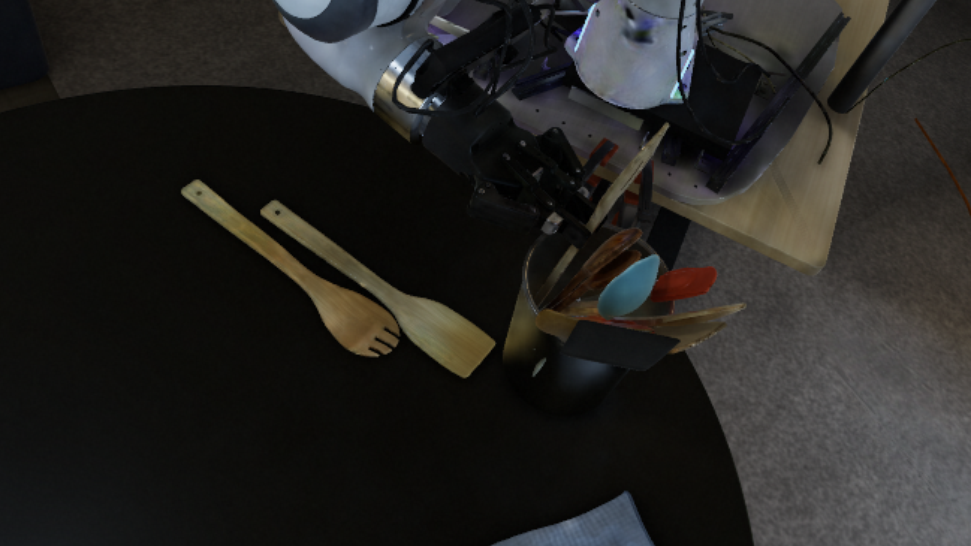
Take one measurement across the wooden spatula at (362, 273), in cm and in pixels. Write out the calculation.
True size ≈ 29.8 cm
Opposite edges: (269, 203), (480, 361)
Apparent size = √((480 - 269)² + (361 - 203)²) = 264 px
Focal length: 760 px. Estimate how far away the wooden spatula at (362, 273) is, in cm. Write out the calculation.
Distance = focal length · true size / apparent size = 760 · 29.8 / 264 = 85.8 cm
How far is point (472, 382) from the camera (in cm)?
79.5
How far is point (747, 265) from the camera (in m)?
1.954
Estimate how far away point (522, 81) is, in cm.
104.5
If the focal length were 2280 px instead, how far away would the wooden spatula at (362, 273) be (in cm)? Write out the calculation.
Distance = focal length · true size / apparent size = 2280 · 29.8 / 264 = 257.4 cm
